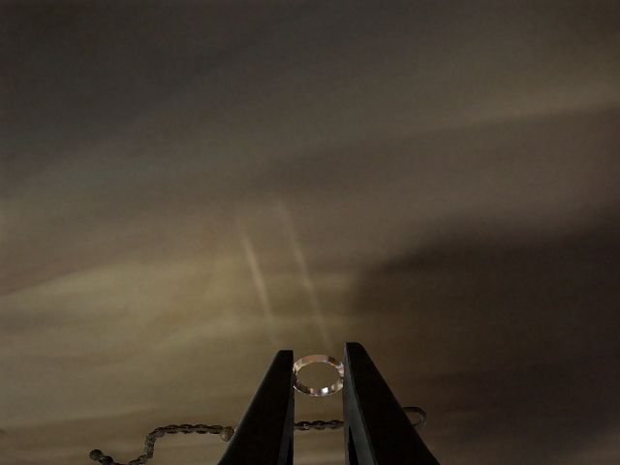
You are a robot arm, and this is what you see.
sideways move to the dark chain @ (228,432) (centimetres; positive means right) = -2.9
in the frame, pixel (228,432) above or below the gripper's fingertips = below
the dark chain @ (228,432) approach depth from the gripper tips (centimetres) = 2.8
